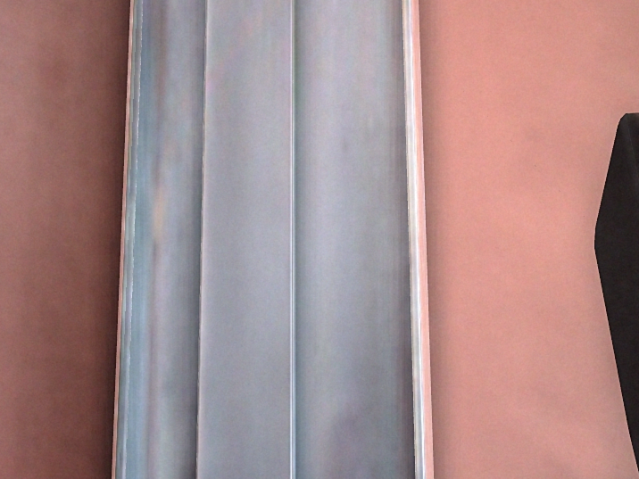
which way to nudge the arm for point 95,235, left or right
Tell me briefly.
left
Is the target, point 89,124, left or right of where the fingers are? Answer in a sentence.
That's left.
How far ahead of your fingertips is point 89,124, counting only the way the gripper faces? Tell me briefly.
4.2 cm along the approach axis.
Distance between end-effector fingertips and point 286,469? Answer in a sentence.
The fingertips are 4.8 cm from point 286,469.
Is the gripper going to be short of point 95,235 even after moving 7.6 cm in the direction it points? Write 1 for yes and 0 for no.
0
